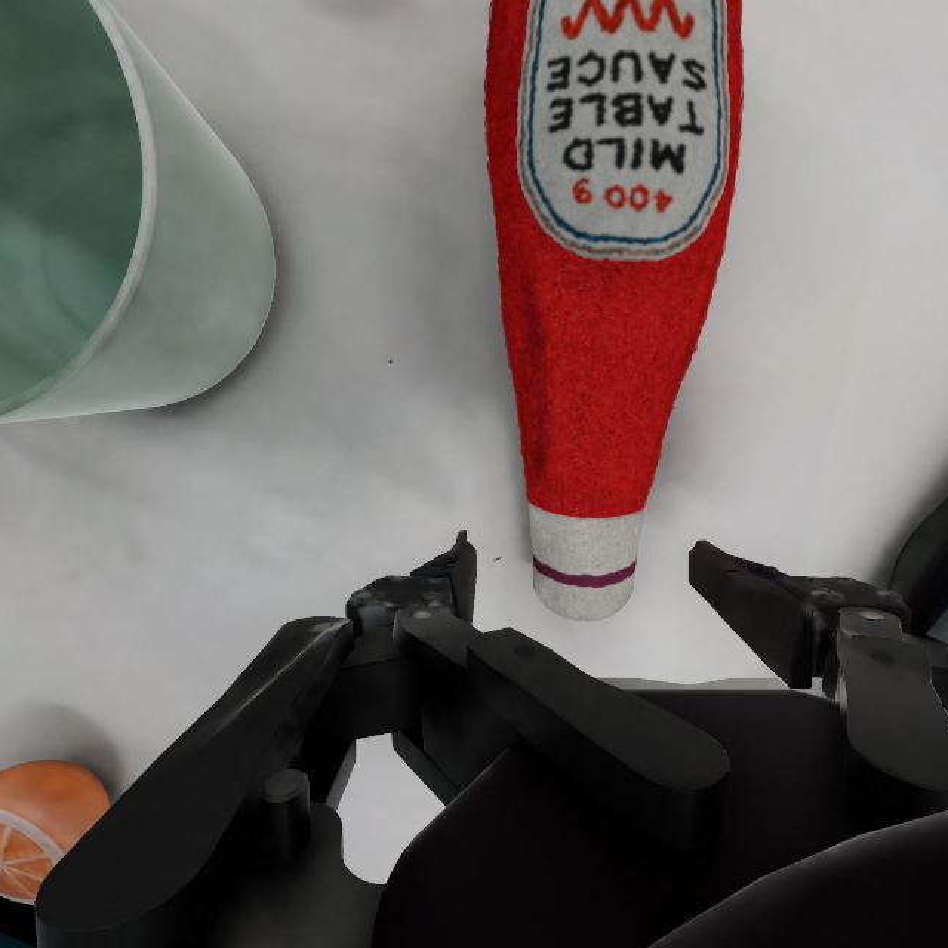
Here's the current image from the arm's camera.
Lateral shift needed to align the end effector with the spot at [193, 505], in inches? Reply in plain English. The left/right gap between the gripper fingers and the spot at [193, 505] measures 6.1 in to the left.
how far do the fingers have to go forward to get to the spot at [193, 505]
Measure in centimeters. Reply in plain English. Ignoring sideways offset, the spot at [193, 505] is ahead of the fingertips along the approach axis by 2.4 cm.
